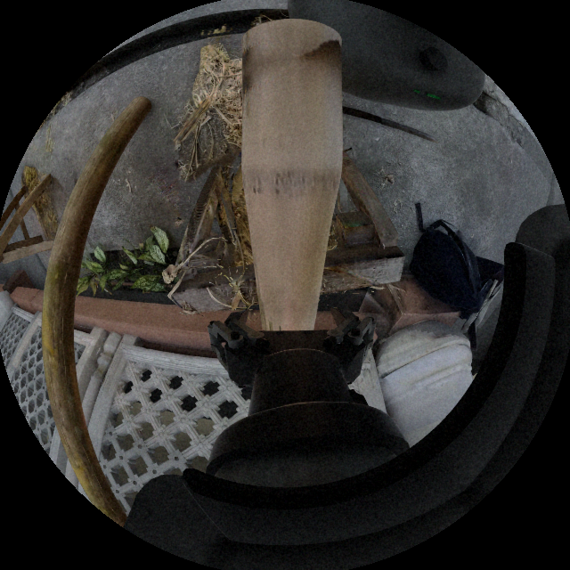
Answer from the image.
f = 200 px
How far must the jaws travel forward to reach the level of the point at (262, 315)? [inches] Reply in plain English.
The point at (262, 315): 0.4 inches.
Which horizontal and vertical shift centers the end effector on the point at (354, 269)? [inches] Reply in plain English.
Move 3.8 inches right and 1.6 inches up to align with the point at (354, 269).
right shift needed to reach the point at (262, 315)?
no
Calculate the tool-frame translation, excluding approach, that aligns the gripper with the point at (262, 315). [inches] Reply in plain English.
In the end effector's frame, pointing the fingers straight at the point at (262, 315) calls for a shift of 1.3 inches left and 0.5 inches down.
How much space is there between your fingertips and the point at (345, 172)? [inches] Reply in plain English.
13.9 inches.
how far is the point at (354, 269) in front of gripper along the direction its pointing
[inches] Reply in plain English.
Approximately 1.9 inches.
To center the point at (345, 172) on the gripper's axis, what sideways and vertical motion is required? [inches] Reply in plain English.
To line the gripper up with the point at (345, 172) in its own frame, it should move 5.3 inches right and 9.8 inches up.
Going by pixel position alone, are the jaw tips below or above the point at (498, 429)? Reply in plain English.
The jaw tips appear above the point at (498, 429) in the image.
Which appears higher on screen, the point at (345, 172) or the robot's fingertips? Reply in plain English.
In the photo, the point at (345, 172) appears higher than the robot's fingertips.
